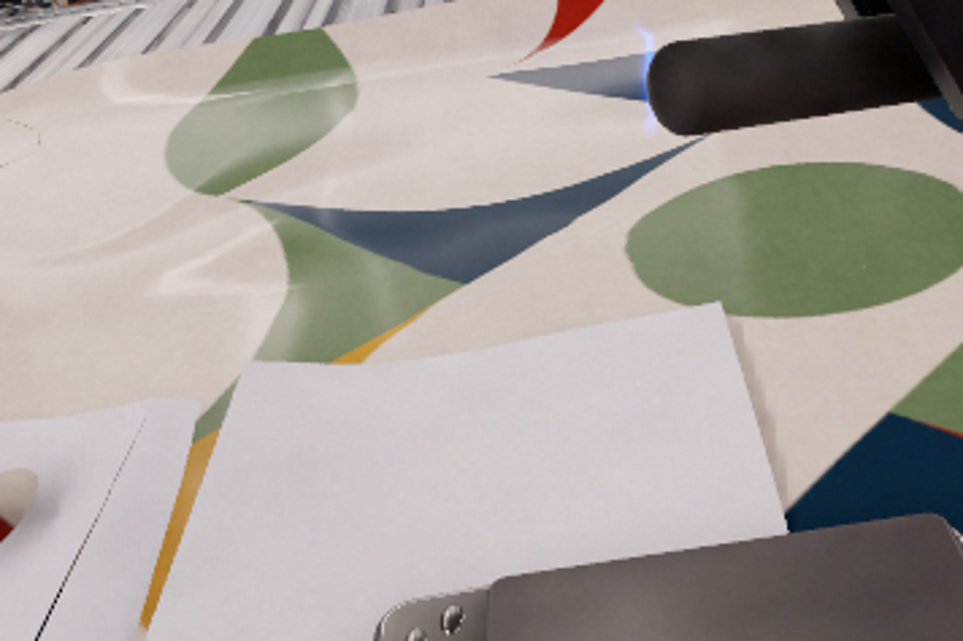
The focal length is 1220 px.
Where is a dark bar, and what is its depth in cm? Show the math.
Location: (788, 55)
Endpoints: (785, 27), (798, 118)
Apparent span = √((798 - 785)² + (118 - 27)²) = 92 px
Actual span ≈ 1.5 cm
Depth = focal length × actual span / apparent span = 1220 × 1.5 / 92 = 19.9 cm
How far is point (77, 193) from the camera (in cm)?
57.4
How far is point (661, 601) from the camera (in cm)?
24.9
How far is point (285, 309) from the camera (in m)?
0.433
